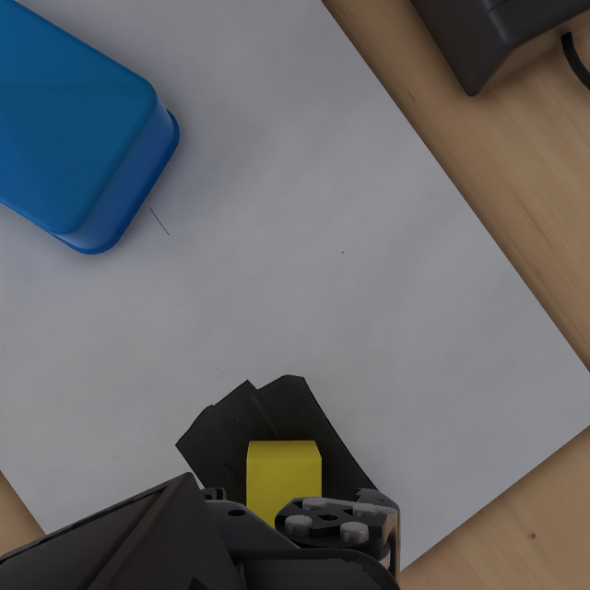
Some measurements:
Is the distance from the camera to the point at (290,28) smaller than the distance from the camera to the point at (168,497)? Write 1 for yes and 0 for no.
0
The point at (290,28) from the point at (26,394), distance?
171 millimeters
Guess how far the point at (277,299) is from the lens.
206 millimeters
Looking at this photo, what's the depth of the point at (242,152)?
208 millimeters
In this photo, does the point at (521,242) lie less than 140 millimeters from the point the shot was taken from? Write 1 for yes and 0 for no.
0
